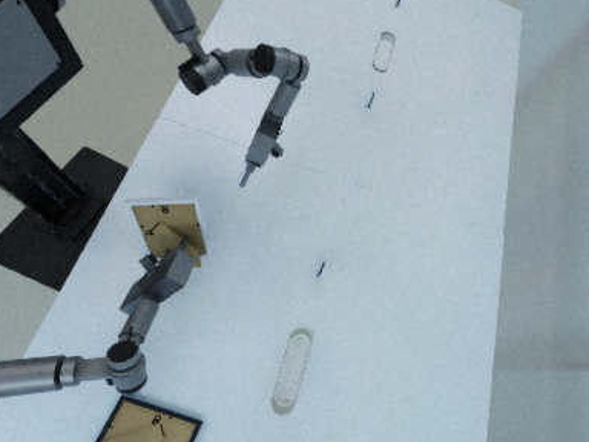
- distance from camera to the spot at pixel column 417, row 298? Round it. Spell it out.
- One hundred fourteen centimetres
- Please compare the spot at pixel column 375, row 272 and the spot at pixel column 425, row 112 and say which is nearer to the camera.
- The spot at pixel column 375, row 272
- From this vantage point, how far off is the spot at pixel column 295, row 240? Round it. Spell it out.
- One hundred eighteen centimetres
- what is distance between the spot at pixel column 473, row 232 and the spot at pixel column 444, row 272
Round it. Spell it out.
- Twenty centimetres
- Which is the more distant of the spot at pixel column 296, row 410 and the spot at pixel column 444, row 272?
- The spot at pixel column 444, row 272
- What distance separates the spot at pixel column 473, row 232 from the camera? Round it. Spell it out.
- One hundred twenty-four centimetres
